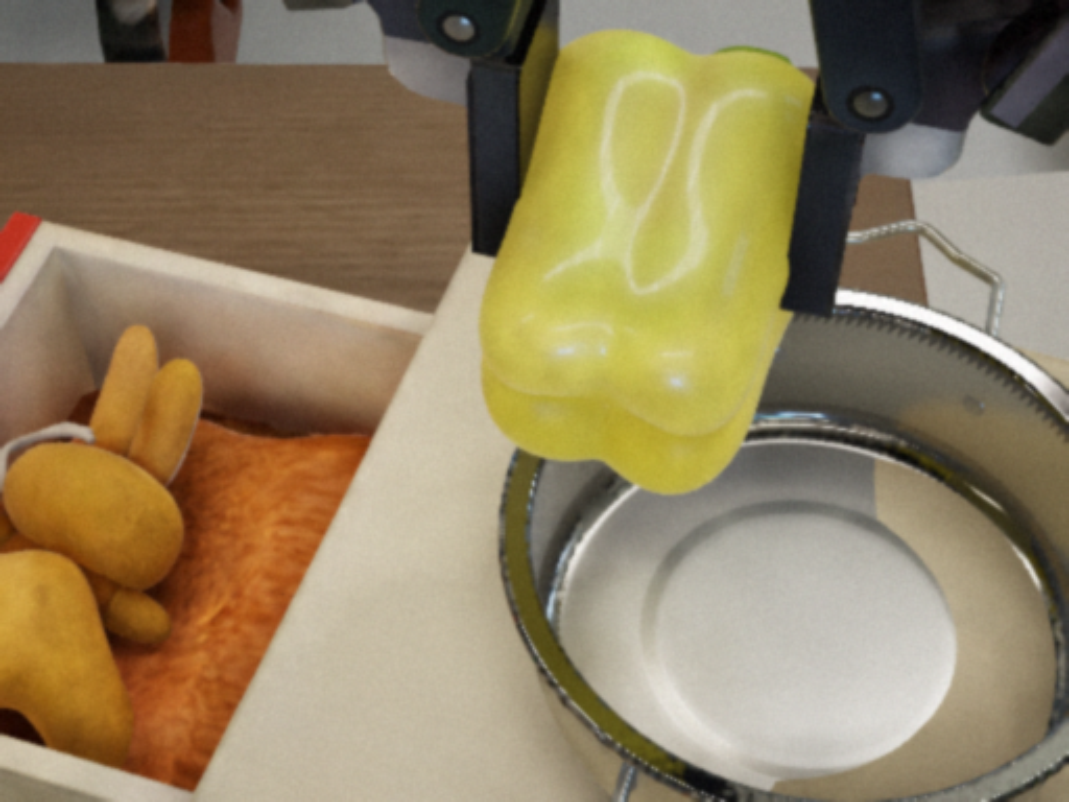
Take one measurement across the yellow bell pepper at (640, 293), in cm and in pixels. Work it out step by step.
Actual span ≈ 5.8 cm
Edge pixels: (589, 459), (717, 50)
Span in the image = sqrt((717 - 589)^2 + (459 - 50)^2) = 429 px
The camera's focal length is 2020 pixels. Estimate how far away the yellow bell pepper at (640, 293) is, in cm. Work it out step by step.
Distance from the camera = focal length * actual span / span in the image = 2020 * 5.8 / 429 = 27.3 cm
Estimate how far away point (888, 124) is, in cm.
24.4
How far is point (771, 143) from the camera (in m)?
0.27
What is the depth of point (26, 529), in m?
0.38
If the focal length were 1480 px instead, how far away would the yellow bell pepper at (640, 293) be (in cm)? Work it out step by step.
Distance from the camera = focal length * actual span / span in the image = 1480 * 5.8 / 429 = 20.0 cm
